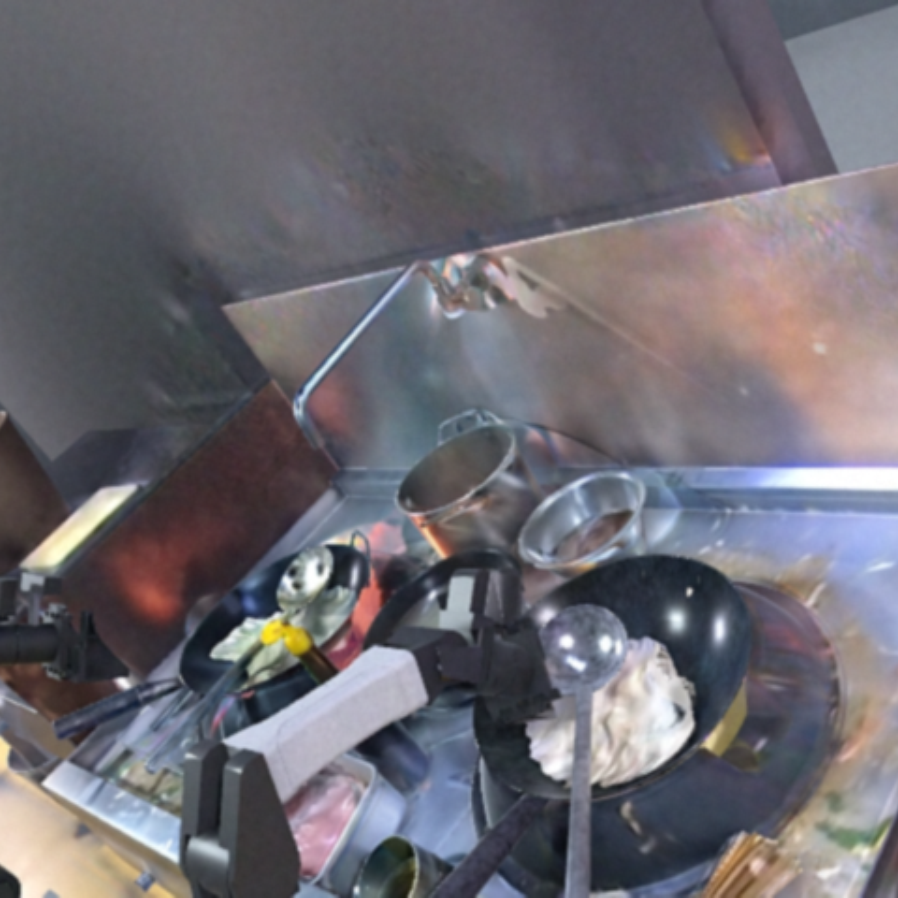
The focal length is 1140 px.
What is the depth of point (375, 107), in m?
1.817
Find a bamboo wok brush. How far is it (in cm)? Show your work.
Position in the image: (760, 874)
Endpoints: (721, 858), (778, 891)
Size in pixels = sqrt((778 - 721)^2 + (891 - 858)^2) = 66 px
Real size ≈ 6.4 cm
Distance = focal length * real size / size in pixels = 1140 * 6.4 / 66 = 110.5 cm
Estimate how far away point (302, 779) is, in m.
0.963
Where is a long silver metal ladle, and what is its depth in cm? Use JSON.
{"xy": [565, 637], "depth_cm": 148.4}
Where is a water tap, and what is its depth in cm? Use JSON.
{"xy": [446, 294], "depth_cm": 166.7}
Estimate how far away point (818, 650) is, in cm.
137.3
